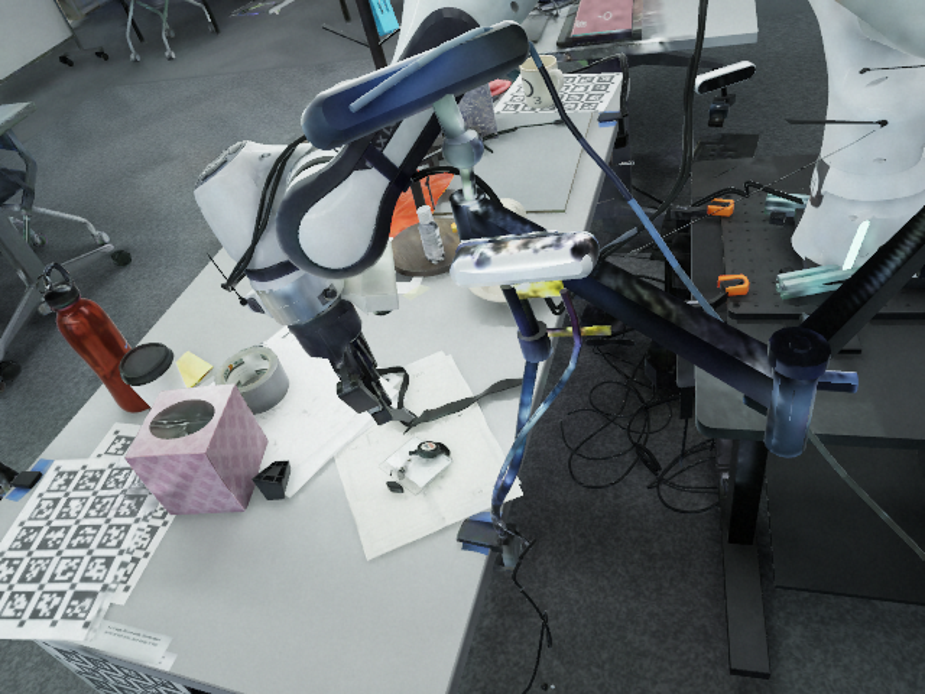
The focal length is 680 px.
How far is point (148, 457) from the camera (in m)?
0.840
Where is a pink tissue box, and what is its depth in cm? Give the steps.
Position in the image: (195, 467)
Edge pixels: (124, 457), (267, 445)
Apparent size = √((267 - 124)² + (457 - 445)²) = 144 px
Physical size ≈ 18.7 cm
Depth = focal length · physical size / apparent size = 680 · 18.7 / 144 = 88.3 cm
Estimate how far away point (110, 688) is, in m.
0.923
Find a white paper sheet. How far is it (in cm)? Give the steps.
Position in the image: (441, 503)
Edge pixels: (348, 502), (495, 439)
Apparent size = √((495 - 348)² + (502 - 439)²) = 160 px
Physical size ≈ 20.9 cm
Depth = focal length · physical size / apparent size = 680 · 20.9 / 160 = 88.8 cm
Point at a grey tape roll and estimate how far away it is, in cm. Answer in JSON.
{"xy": [269, 396], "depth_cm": 102.6}
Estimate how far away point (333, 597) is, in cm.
79.1
